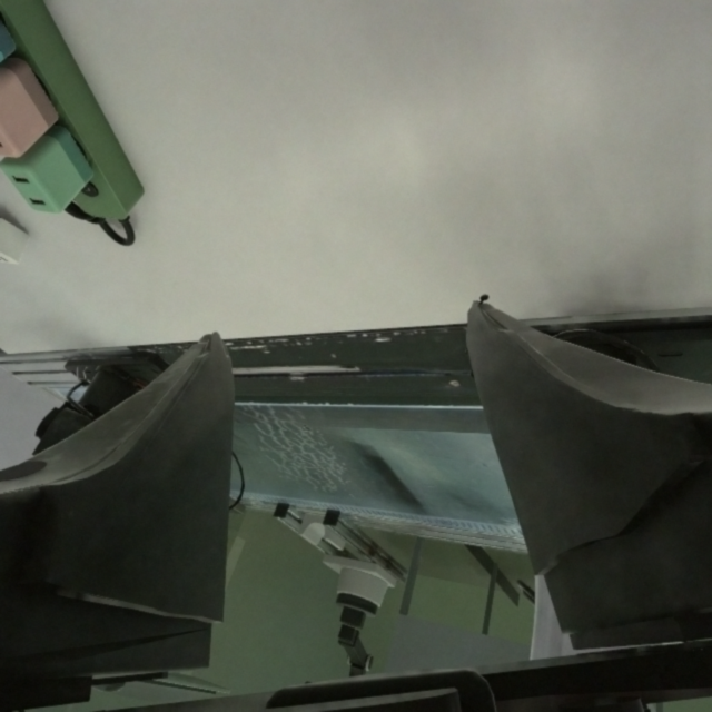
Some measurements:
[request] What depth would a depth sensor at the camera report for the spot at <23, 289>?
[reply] It's roughly 65.9 centimeters from the lens.
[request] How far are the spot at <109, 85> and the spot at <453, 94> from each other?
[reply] 23.5 centimeters
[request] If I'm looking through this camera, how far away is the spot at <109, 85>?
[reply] Looks like 36.8 centimeters.
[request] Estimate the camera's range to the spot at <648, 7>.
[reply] Maybe 24.3 centimeters.
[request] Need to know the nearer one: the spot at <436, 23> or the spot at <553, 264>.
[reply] The spot at <436, 23> is the nearer one.
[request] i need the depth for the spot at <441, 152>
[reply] I'd say 33.5 centimeters.
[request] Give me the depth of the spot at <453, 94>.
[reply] That's 30.2 centimeters.
